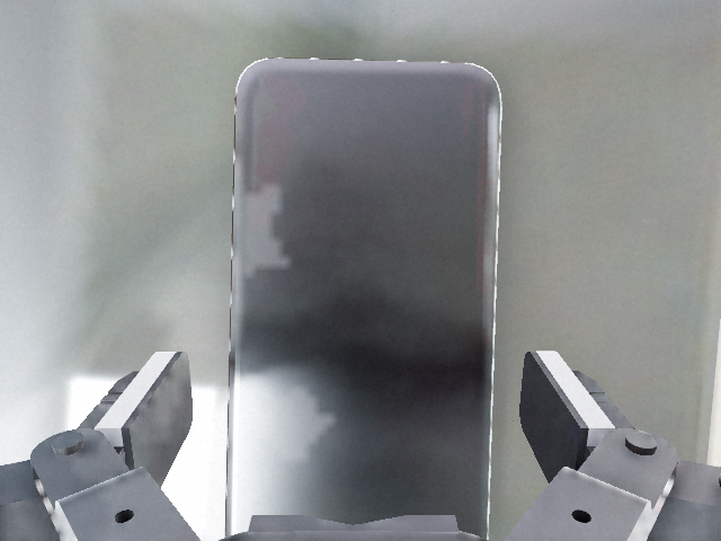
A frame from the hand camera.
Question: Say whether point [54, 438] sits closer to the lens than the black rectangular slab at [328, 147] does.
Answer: Yes.

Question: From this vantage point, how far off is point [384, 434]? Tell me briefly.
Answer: About 165 mm.

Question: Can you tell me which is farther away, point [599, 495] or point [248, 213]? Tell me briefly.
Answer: Point [248, 213] is farther.

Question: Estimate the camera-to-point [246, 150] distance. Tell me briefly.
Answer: 164 mm or so.

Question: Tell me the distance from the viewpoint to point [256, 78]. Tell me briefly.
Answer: Depth: 164 mm.

